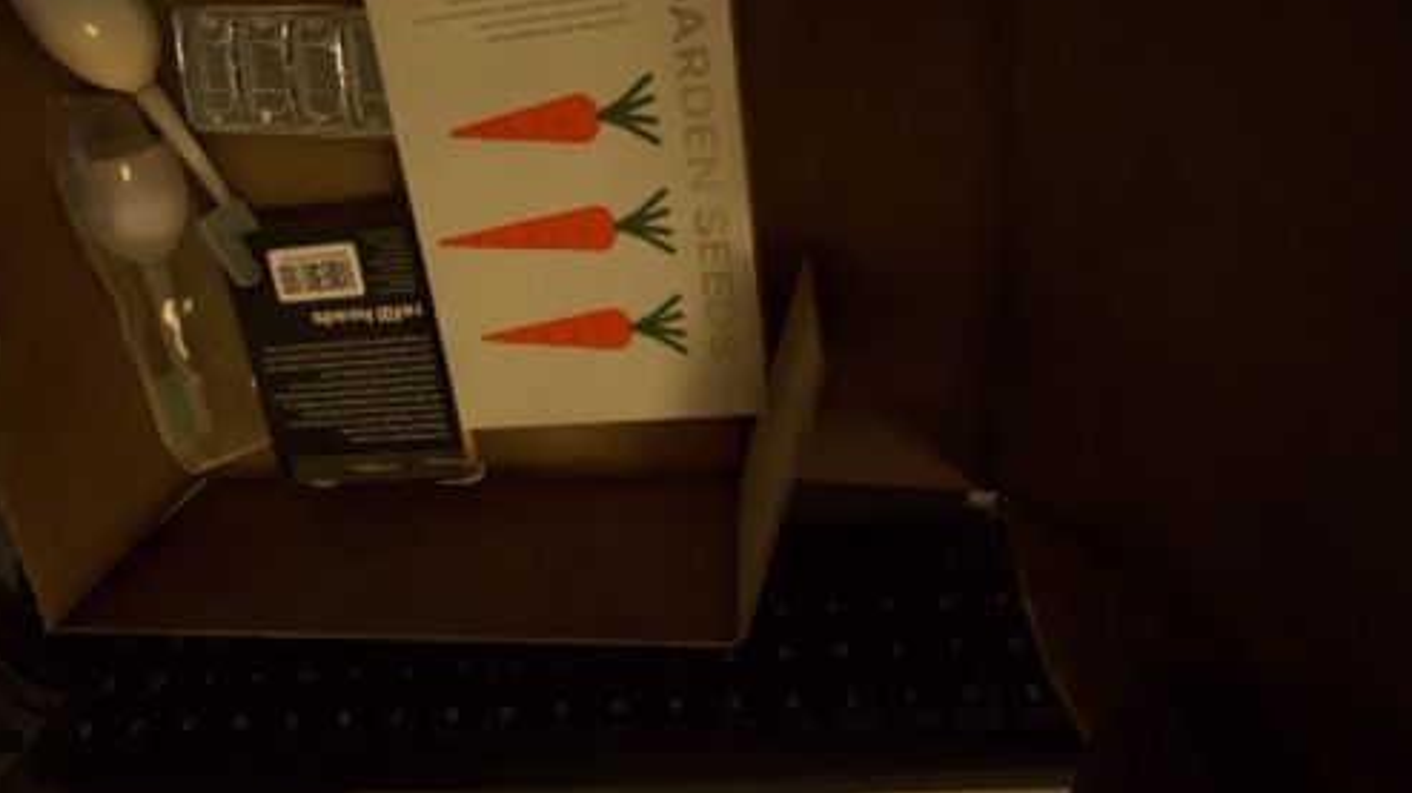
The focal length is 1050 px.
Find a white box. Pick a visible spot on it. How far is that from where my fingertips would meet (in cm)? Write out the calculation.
Where the fingertips would meet: at (469, 608), depth ≈ 8.3 cm
White box: at (571, 293), depth ≈ 35.2 cm
Ahead = object depth - fingertip depth = 35.2 - 8.3 = 26.9 cm
Right of the fingertips ≈ 0.8 cm
Down from the fingertips ≈ -3.7 cm
Straight-line distance = √(ahead² + right² + down²) = √(26.9² + 0.8² + (-3.7)²) = 27.2 cm
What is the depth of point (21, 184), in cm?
35.9
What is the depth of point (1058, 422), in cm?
33.3
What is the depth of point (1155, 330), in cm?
28.4
